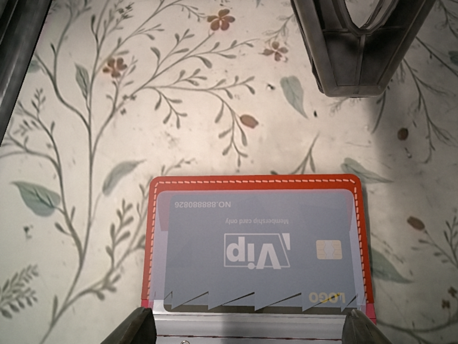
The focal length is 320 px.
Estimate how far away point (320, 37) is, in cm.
7.5
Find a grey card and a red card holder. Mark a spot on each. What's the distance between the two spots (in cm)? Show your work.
Grey card: pixel (316, 310), depth ≈ 13.8 cm
Red card holder: pixel (259, 227), depth ≈ 15.0 cm
Difference in the image plane ≈ 4.2 cm
Depth difference = 15.0 − 13.8 = 1.2 cm
Distance = √(difference in the image plane² + depth difference²) = √(4.2² + 1.2²) = 4.4 cm
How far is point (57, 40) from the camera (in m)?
0.22
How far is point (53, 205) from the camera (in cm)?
17.3
